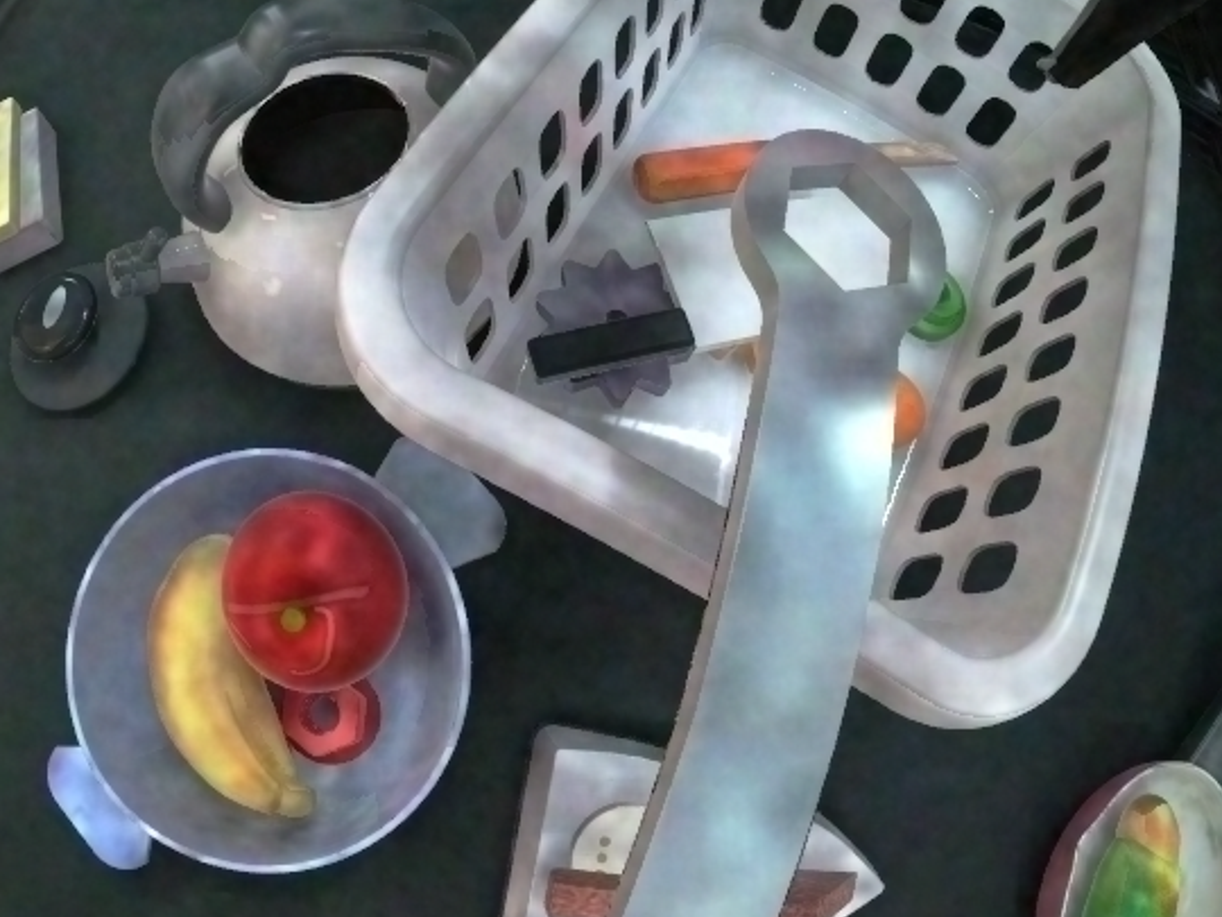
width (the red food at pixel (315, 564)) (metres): 0.052
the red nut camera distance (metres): 0.245
